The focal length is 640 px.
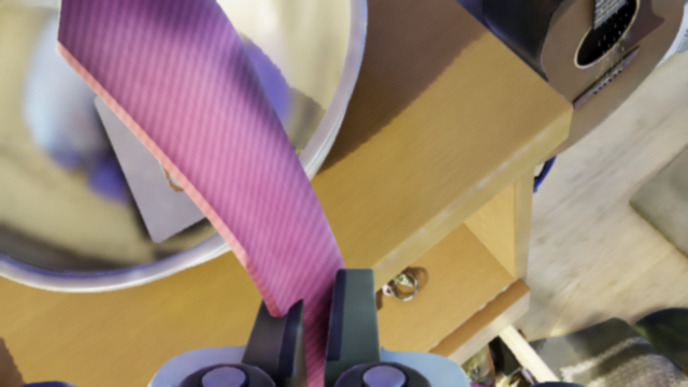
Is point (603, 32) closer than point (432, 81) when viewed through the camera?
No

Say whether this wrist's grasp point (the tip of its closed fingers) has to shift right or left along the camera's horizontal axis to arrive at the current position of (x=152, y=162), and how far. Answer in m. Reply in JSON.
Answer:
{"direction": "left", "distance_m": 0.086}

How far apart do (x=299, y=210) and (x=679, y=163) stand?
5.953ft

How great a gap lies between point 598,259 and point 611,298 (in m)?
0.104

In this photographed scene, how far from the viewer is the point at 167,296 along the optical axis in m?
0.292

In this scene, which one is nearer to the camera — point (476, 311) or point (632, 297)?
point (476, 311)

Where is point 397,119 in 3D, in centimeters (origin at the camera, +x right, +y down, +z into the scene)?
(2.4, -3.4, 29.3)

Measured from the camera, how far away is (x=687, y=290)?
1.590 m

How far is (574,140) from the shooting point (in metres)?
1.193

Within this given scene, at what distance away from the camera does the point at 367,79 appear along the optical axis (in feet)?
0.999

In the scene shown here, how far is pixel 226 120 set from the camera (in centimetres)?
10.5

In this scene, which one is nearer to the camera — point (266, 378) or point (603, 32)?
point (266, 378)

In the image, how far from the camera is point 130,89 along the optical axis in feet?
0.317

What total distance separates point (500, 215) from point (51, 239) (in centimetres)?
31.5

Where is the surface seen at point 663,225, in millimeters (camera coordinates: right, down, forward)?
(824, 82, 1646)

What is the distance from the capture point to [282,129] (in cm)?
11.7

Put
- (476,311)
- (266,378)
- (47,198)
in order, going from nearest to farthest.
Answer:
(266,378), (47,198), (476,311)

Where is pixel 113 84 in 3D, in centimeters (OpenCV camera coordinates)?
(-3.4, -1.6, 9.6)

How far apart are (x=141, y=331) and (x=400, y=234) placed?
12.5 centimetres

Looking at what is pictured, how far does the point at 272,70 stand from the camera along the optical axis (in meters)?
0.315

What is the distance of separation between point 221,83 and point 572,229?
1.724 m

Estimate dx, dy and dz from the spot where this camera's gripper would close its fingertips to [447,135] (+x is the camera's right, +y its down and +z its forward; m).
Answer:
(0.051, -0.048, 0.165)

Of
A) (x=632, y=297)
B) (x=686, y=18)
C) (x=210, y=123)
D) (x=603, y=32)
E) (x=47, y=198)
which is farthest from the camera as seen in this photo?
(x=632, y=297)

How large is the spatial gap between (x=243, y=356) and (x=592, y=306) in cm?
170.0

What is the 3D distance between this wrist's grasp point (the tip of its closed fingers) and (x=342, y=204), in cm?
16.8

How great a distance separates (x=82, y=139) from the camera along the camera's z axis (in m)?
0.316

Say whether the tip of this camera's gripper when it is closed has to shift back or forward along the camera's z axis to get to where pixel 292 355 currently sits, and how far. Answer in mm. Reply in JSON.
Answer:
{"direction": "back", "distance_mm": 35}
